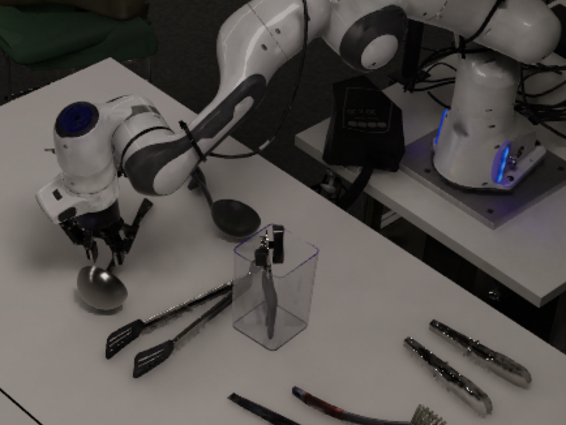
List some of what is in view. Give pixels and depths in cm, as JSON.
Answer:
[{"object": "black ladle", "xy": [235, 223], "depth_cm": 287.8}, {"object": "metal ladle", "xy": [114, 295], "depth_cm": 271.1}, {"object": "black box", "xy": [354, 110], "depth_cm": 311.7}]

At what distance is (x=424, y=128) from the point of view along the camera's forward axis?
10.528ft

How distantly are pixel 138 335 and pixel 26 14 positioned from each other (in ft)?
4.87

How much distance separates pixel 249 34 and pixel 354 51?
0.17 m

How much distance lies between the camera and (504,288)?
3320 millimetres

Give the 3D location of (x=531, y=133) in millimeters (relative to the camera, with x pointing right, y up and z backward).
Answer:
(456, 145, -3064)

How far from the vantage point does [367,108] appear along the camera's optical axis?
3123 mm

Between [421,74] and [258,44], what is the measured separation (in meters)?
0.84

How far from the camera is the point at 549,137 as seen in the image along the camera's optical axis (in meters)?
3.21

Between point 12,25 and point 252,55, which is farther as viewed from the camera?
point 12,25

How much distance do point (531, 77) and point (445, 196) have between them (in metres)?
0.47

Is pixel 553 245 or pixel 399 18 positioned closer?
pixel 399 18

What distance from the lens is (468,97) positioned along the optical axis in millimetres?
2931

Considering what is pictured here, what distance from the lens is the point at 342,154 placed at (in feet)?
10.06

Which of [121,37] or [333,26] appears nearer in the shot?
[333,26]

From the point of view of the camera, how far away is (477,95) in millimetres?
2919

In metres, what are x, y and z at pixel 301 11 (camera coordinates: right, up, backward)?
(0.029, 0.311, -2.569)

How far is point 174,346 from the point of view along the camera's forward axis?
2.67m
